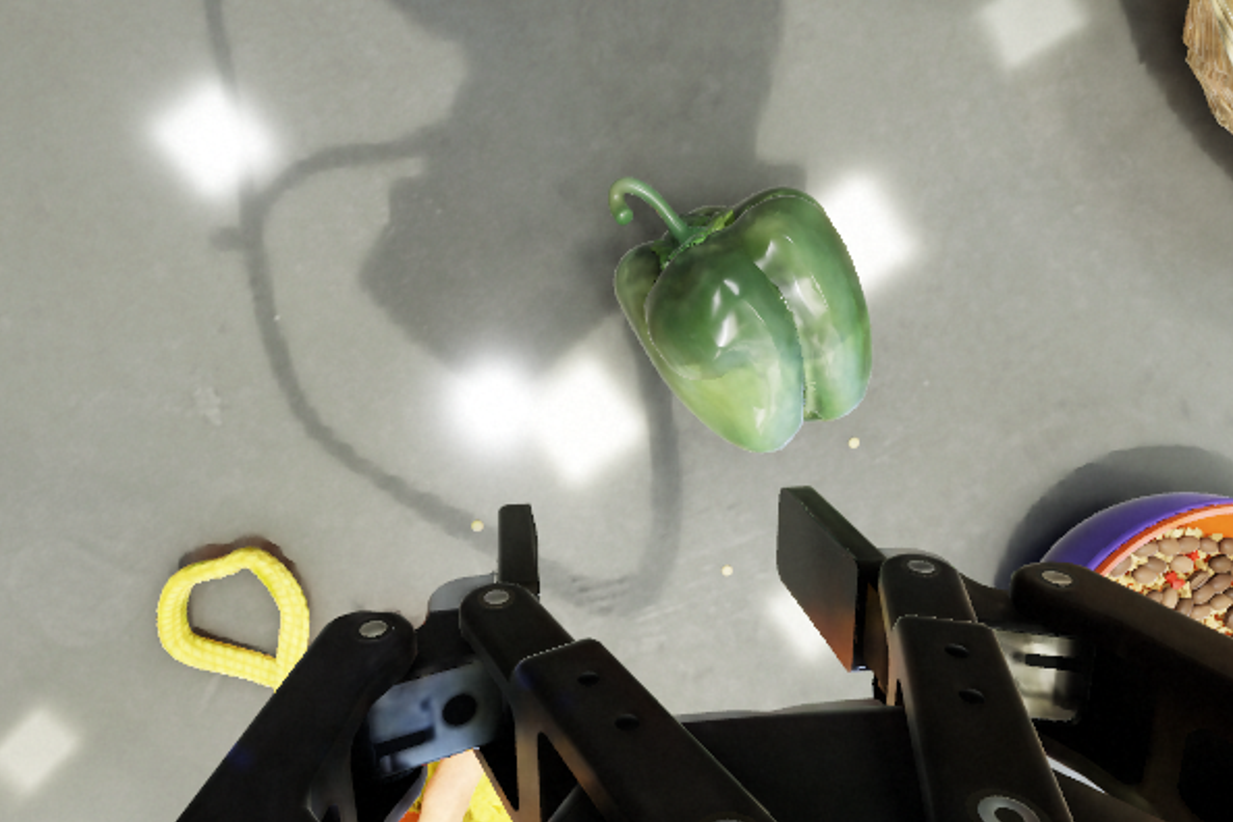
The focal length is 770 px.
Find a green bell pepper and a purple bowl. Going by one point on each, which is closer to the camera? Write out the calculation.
Green bell pepper: at (727, 339), depth ≈ 24.2 cm
Purple bowl: at (1092, 551), depth ≈ 31.2 cm
Compare the depths: 24.2 < 31.2
Answer: green bell pepper
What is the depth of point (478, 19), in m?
0.290
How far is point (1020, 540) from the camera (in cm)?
35.2
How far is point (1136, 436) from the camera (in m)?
0.345
